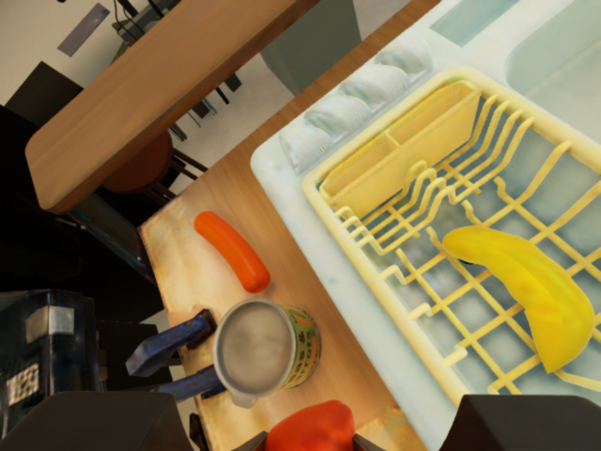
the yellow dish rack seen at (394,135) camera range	8 inches
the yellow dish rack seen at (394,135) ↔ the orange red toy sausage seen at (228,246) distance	7 inches
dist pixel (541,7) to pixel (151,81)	12 inches
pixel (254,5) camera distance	11 inches
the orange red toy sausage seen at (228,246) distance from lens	11 inches
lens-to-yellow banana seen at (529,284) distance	6 inches
